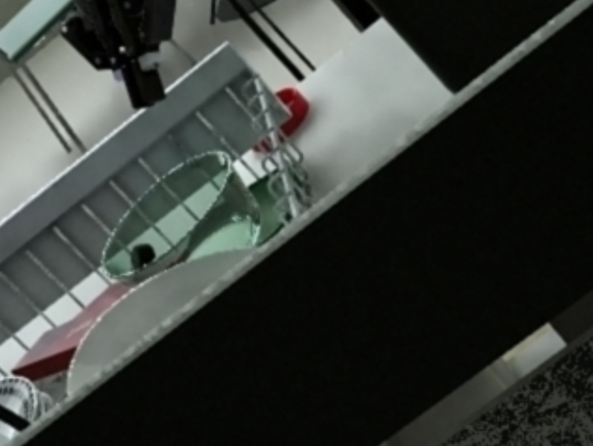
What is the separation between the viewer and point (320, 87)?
1.52m

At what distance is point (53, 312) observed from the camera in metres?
1.56

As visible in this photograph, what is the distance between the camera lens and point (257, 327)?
0.95 m

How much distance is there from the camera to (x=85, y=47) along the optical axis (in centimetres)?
126.0

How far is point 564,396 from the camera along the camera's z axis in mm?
1025

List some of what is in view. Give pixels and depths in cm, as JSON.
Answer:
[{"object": "white wire dish rack", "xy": [182, 124], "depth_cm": 141.0}, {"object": "clear green bowl", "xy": [204, 188], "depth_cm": 136.6}]

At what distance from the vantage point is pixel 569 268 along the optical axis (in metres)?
0.96

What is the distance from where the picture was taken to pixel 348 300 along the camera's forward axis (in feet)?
3.13

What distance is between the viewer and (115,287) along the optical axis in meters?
1.35
